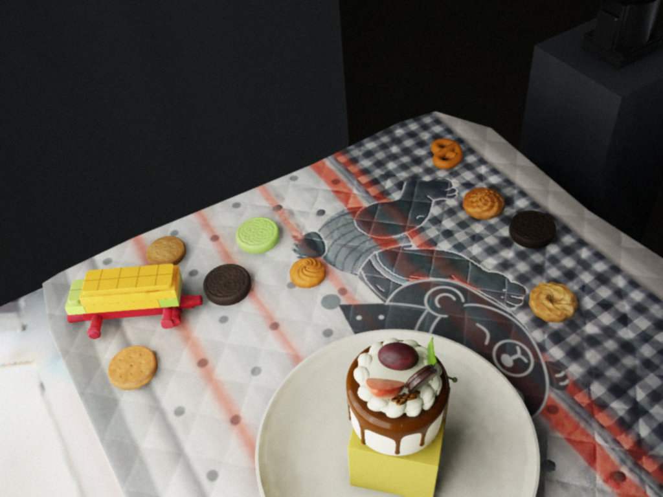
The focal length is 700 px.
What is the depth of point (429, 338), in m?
0.55
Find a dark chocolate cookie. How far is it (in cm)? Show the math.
Location: (223, 287)
Edge pixels: (204, 290), (251, 279)
Apparent size = sqrt((251 - 204)^2 + (290 - 279)^2) = 48 px
True size: about 4.3 cm
Depth = focal length * true size / apparent size = 700 * 4.3 / 48 = 62.7 cm
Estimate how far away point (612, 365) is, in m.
0.55
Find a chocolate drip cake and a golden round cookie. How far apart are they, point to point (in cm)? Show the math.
Chocolate drip cake: at (394, 387), depth: about 40.4 cm
Golden round cookie: at (129, 363), depth: about 57.7 cm
Gap across the image: about 20.3 cm
Depth gap = 57.7 - 40.4 = 17.3 cm
Distance = sqrt(gap across the image^2 + depth gap^2) = sqrt(20.3^2 + 17.3^2) = 26.7 cm
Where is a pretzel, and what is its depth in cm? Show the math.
Location: (454, 159)
Edge pixels: (434, 154), (462, 154)
Apparent size = 462 - 434 = 28 px
True size: about 2.9 cm
Depth = focal length * true size / apparent size = 700 * 2.9 / 28 = 72.5 cm
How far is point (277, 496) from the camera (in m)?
0.48
